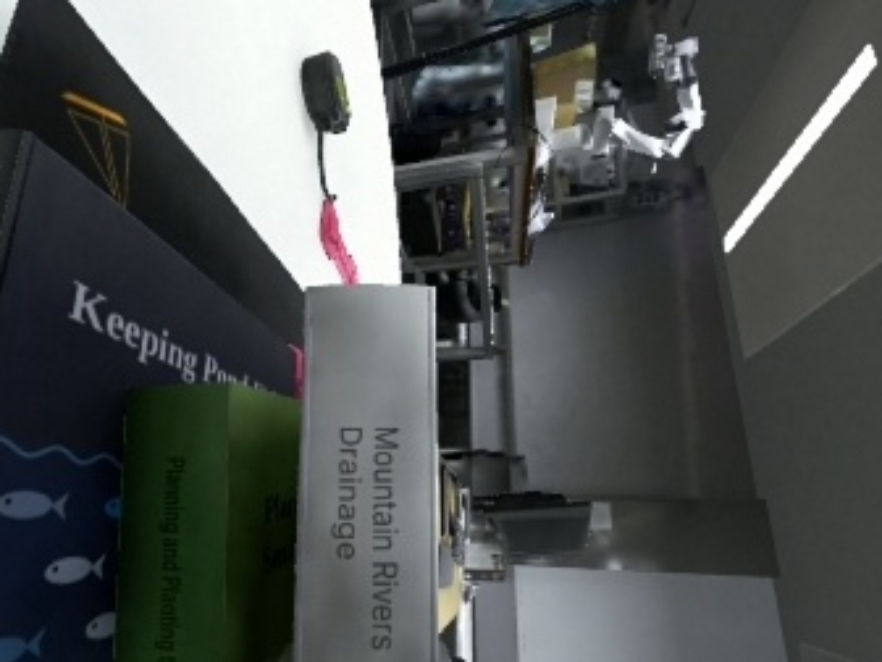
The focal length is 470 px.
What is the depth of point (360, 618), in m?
0.122
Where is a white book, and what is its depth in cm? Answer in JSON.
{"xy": [358, 397], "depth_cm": 13.1}
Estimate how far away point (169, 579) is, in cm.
16.5
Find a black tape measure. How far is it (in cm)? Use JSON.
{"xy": [316, 88], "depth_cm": 49.3}
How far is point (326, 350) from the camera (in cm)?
13.4
